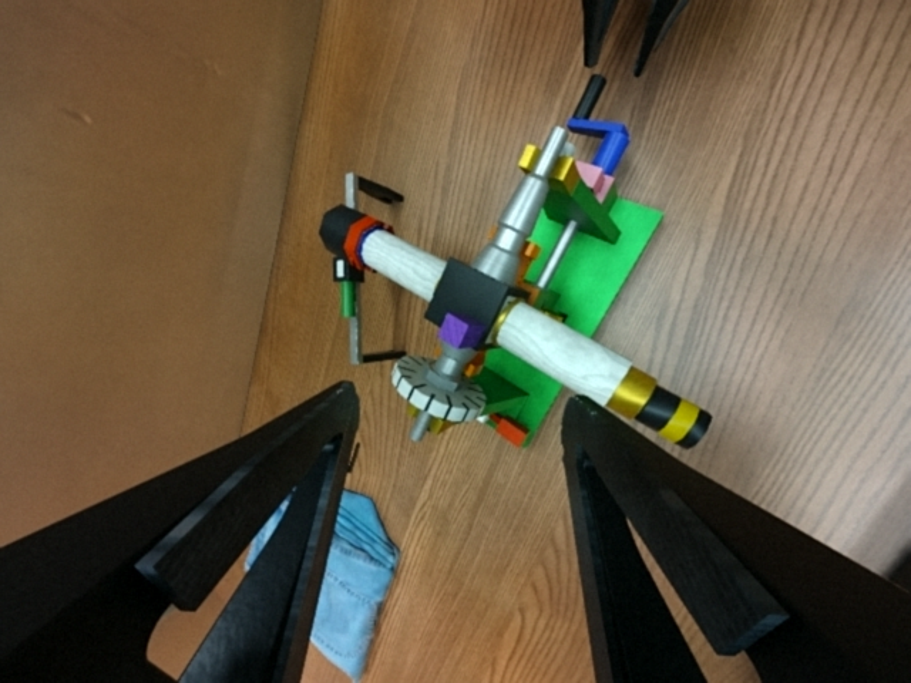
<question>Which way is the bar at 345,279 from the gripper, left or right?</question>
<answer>left</answer>
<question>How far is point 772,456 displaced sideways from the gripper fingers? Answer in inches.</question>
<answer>9.8 in to the right</answer>
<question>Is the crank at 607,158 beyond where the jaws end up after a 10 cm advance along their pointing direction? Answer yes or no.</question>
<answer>yes</answer>
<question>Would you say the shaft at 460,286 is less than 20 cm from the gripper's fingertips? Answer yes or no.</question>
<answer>yes</answer>
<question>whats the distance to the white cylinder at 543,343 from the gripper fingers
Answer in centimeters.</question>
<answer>approx. 9.9 cm</answer>
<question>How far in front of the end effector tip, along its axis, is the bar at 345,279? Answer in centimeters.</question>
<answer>approx. 25.6 cm</answer>
